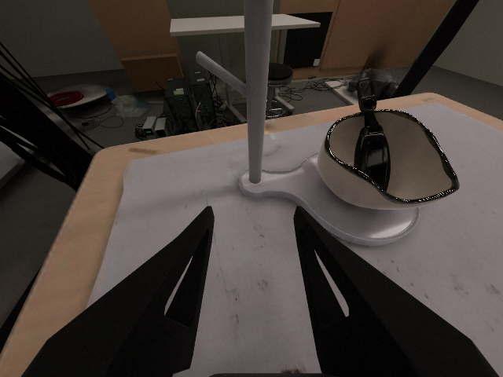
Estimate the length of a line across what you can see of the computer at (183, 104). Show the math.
True size ≈ 19.5 cm
Edge pixels: (169, 109), (193, 102)
Apparent size = √((193 − 169)² + (109 − 102)²) = 25 px
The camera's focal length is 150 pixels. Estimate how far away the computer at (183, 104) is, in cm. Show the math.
Distance from the camera = focal length × true size ÷ apparent size = 150 × 19.5 ÷ 25 = 117.0 cm
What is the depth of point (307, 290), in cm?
8.7
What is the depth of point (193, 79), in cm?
125.0
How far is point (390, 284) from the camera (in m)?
0.049
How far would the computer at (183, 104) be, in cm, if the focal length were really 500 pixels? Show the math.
Distance from the camera = focal length × true size ÷ apparent size = 500 × 19.5 ÷ 25 = 390.0 cm
